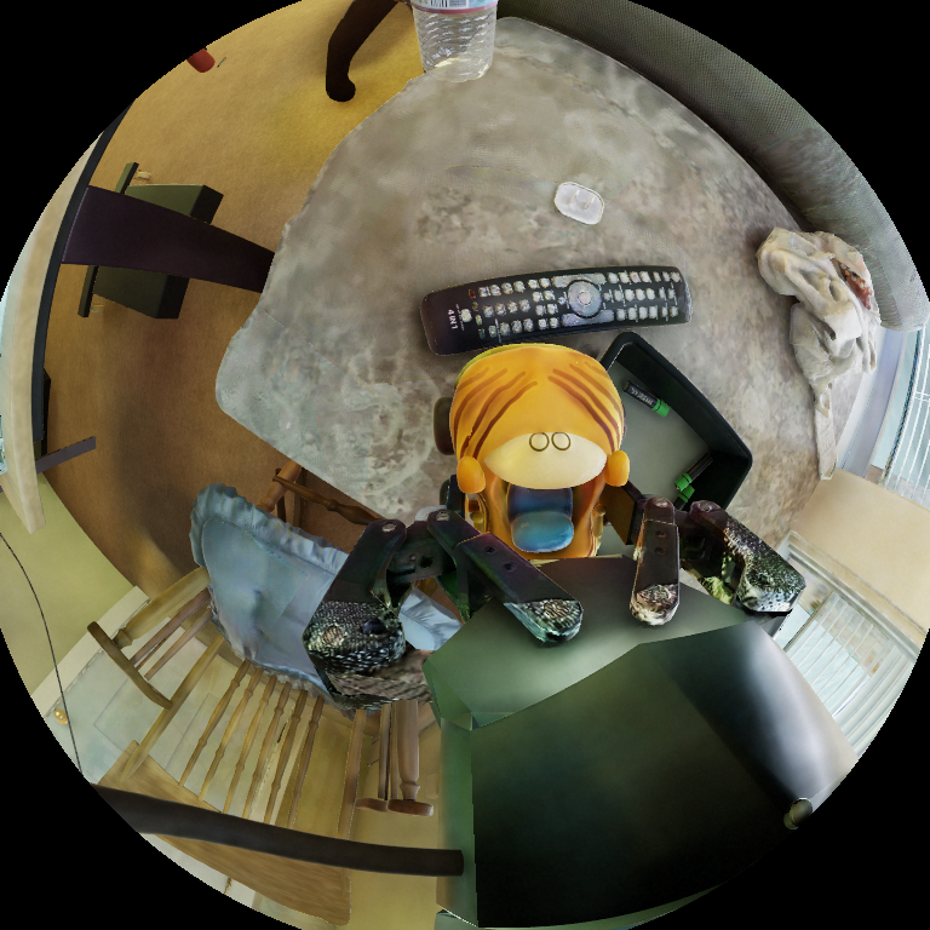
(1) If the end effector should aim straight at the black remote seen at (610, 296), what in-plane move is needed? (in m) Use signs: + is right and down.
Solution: (0.070, -0.104)
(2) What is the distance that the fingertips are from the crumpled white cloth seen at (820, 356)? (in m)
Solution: 0.333
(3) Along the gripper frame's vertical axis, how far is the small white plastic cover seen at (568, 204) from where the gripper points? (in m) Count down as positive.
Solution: -0.184
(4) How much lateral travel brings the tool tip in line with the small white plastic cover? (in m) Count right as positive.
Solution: 0.047
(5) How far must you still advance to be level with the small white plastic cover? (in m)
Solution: 0.115
